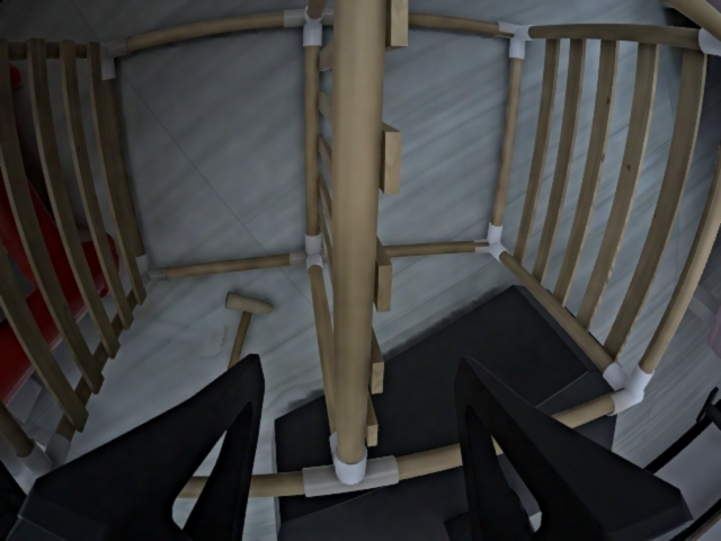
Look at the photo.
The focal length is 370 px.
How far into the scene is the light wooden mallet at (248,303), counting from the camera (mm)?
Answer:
The light wooden mallet at (248,303) lies at roughly 516 millimetres from the camera.
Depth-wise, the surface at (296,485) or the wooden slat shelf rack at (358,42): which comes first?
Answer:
Of the surface at (296,485) and the wooden slat shelf rack at (358,42), the camera is closer to the wooden slat shelf rack at (358,42).
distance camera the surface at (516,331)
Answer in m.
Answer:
Seen from the camera, the surface at (516,331) lies at a depth of 0.496 metres.
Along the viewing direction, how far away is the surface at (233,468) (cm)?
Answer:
Relative to the camera, the surface at (233,468) sits at a depth of 8.5 centimetres.
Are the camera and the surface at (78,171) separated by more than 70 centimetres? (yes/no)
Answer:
no
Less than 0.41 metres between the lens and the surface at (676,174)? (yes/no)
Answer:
yes
